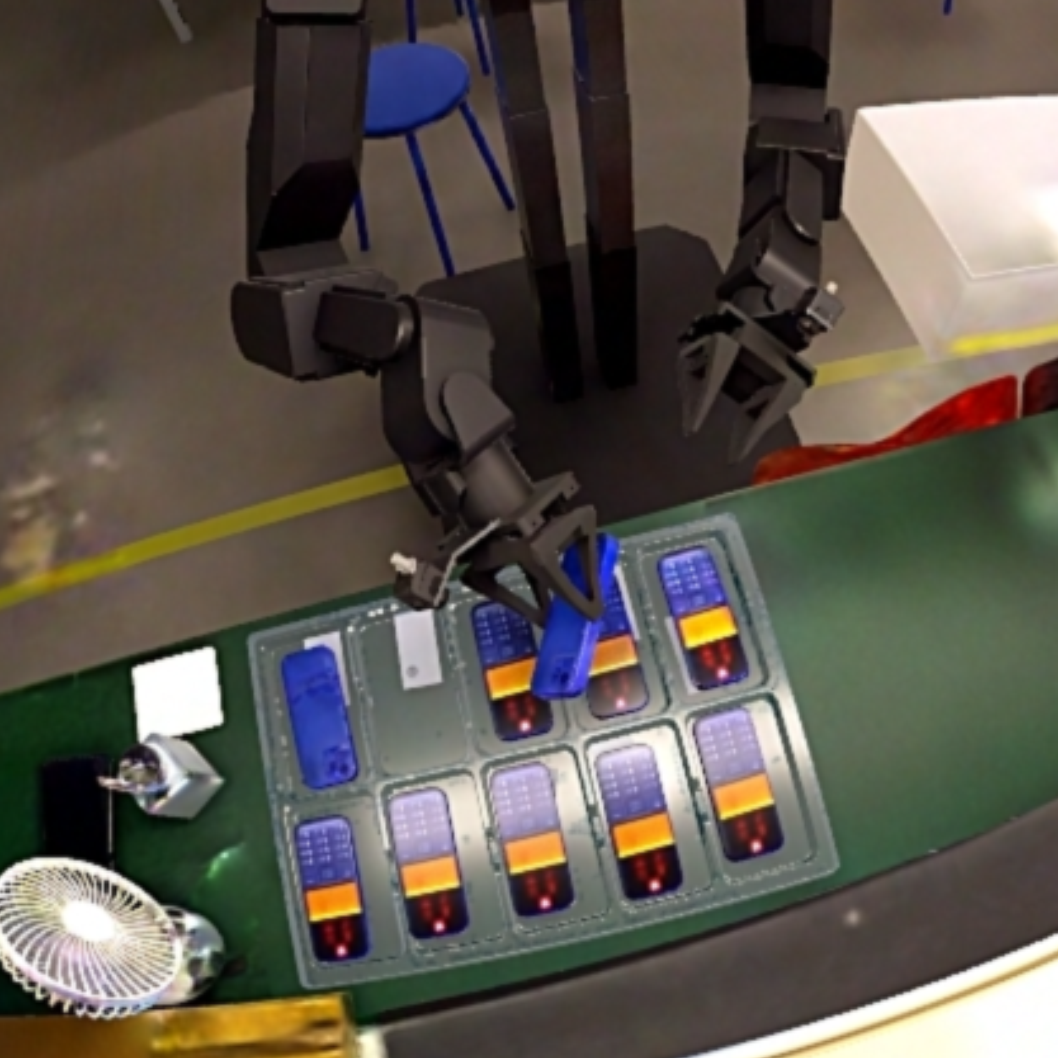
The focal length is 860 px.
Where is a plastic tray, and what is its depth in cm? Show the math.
Position in the image: (412, 724)
Edge pixels: (271, 822), (791, 692)
Apparent size = sqrt((791 - 271)^2 + (822 - 692)^2) = 536 px
Real size: about 47.0 cm
Distance from the camera = focal length * real size / apparent size = 860 * 47.0 / 536 = 75.4 cm
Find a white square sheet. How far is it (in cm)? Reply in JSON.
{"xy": [176, 696], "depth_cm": 80.5}
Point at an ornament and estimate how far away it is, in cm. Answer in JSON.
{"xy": [191, 782], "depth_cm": 71.1}
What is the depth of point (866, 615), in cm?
72.6
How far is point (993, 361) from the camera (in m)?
1.566
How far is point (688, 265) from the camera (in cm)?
146.3
